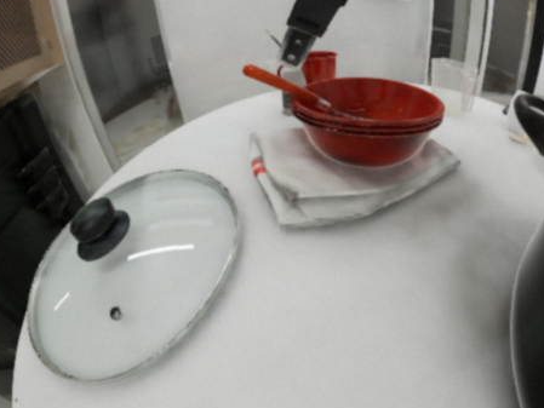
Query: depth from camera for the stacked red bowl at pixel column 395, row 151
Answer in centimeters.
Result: 22.5 cm
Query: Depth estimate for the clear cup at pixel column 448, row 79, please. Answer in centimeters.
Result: 33.4 cm
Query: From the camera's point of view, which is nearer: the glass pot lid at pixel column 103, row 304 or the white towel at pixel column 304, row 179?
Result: The glass pot lid
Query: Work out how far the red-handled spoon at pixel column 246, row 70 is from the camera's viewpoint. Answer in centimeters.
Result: 25.4 cm
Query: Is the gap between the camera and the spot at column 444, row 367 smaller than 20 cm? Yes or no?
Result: Yes
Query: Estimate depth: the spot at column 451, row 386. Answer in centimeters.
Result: 10.2 cm
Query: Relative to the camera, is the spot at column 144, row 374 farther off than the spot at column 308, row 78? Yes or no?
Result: No
